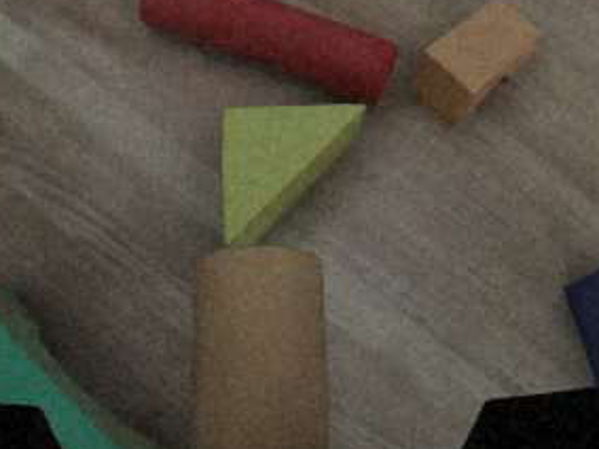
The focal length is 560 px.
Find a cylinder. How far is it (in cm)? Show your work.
Pixel: (269, 310)
Endpoints: (192, 374), (325, 374)
Apparent size = 325 - 192 = 133 px
True size: about 3.6 cm
Distance from the camera = focal length * true size / apparent size = 560 * 3.6 / 133 = 15.2 cm
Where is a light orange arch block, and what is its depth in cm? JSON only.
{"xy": [475, 66], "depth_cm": 28.2}
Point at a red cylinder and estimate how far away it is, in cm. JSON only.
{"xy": [202, 13], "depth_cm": 30.5}
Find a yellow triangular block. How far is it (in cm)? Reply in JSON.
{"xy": [269, 159], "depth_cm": 26.5}
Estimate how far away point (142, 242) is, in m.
0.29
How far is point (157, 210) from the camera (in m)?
0.30
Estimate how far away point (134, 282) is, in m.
0.29
